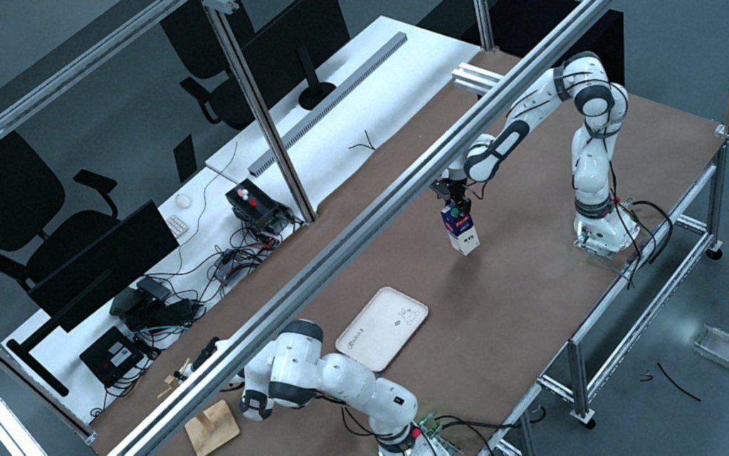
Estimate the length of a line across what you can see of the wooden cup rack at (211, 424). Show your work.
Actual span: about 16.3 cm
Edge pixels: (190, 439), (233, 418)
Span in the image = sqrt((233 - 190)^2 + (439 - 418)^2) = 48 px
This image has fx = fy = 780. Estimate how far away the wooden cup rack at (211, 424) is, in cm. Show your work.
Distance from the camera = focal length * actual span / span in the image = 780 * 16.3 / 48 = 264.9 cm
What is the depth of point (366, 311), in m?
2.824
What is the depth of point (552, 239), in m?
2.823
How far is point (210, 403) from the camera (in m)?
2.741
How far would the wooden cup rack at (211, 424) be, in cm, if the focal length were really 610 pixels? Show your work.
Distance from the camera = focal length * actual span / span in the image = 610 * 16.3 / 48 = 207.1 cm
